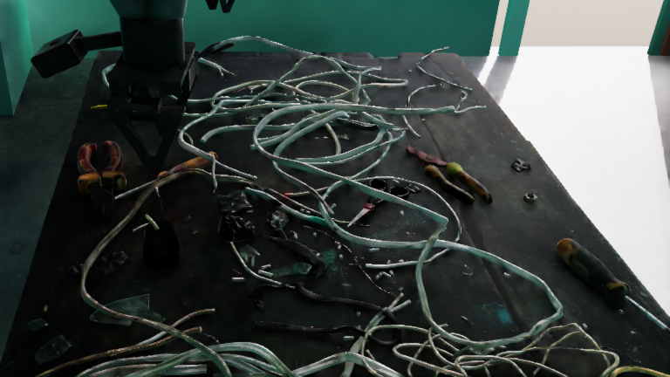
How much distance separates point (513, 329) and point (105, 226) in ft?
1.584

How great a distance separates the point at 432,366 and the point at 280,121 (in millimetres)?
581

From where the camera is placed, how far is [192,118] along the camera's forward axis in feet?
3.654

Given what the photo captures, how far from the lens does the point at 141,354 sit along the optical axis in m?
0.683

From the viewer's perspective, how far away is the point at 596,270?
0.811 meters

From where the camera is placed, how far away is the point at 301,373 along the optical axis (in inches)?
25.84

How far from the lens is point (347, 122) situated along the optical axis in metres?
1.113

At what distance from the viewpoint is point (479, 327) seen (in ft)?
2.463

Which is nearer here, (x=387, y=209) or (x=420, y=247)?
(x=420, y=247)

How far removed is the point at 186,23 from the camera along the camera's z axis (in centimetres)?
317.9

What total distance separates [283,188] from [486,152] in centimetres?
33.1

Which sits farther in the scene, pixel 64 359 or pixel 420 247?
pixel 420 247

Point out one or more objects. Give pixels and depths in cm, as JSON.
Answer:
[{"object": "tan cable", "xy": [218, 361], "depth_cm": 63.6}, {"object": "long white cable", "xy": [210, 49], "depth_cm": 128.7}]

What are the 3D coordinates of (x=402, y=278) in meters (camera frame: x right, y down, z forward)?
(0.077, 0.102, 0.811)

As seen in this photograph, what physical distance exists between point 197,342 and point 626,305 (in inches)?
18.68

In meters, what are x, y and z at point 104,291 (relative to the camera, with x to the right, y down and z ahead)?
(-0.243, 0.109, 0.756)

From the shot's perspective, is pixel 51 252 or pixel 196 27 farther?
pixel 196 27

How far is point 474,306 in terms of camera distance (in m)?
0.779
